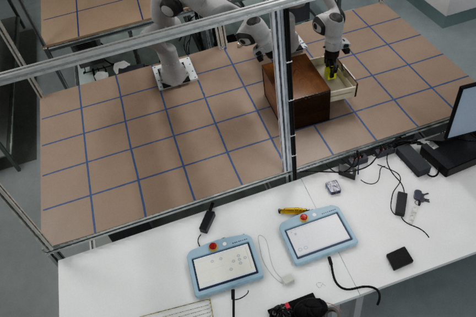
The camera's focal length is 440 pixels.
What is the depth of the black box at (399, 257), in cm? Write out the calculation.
Real size ≈ 9.5 cm
Endpoints: (389, 262), (409, 254)
Size in pixels = √((409 - 389)² + (262 - 254)²) = 22 px
Depth = focal length × real size / size in pixels = 440 × 9.5 / 22 = 190.0 cm
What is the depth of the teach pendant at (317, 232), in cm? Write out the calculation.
Real size ≈ 30.1 cm
Endpoints: (285, 244), (347, 222)
Size in pixels = √((347 - 285)² + (244 - 222)²) = 66 px
Depth = focal length × real size / size in pixels = 440 × 30.1 / 66 = 200.7 cm
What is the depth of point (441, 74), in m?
2.52
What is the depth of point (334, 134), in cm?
227.9
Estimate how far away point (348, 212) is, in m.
2.04
